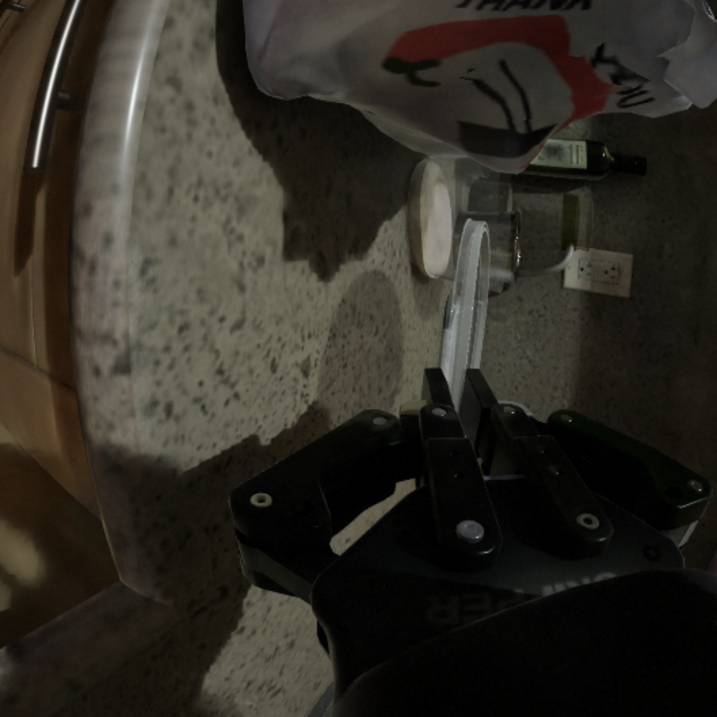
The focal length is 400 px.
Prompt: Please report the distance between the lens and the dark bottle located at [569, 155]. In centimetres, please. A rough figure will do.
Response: around 48 centimetres

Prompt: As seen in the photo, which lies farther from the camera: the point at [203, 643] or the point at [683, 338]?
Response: the point at [683, 338]

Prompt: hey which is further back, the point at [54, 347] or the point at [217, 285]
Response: the point at [54, 347]

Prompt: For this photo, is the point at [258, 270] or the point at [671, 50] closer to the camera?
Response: the point at [671, 50]

